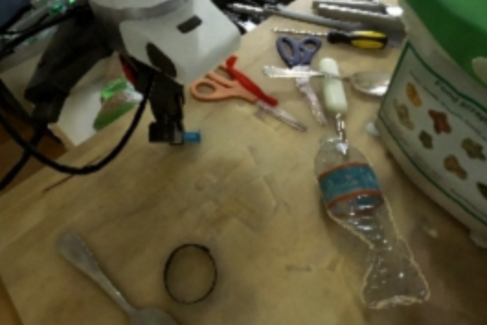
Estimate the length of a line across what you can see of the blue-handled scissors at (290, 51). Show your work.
Actual size ≈ 6.1 cm
Edge pixels: (277, 51), (314, 53)
Size in pixels = √((314 − 277)² + (53 − 51)²) = 37 px
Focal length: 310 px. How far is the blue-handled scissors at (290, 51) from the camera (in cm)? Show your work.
Depth = focal length × actual size ÷ size in pixels = 310 × 6.1 ÷ 37 = 51.1 cm
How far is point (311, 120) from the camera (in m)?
0.445
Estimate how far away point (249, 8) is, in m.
0.878
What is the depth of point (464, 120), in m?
0.281
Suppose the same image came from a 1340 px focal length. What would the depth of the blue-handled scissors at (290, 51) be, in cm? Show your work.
Depth = focal length × actual size ÷ size in pixels = 1340 × 6.1 ÷ 37 = 220.9 cm
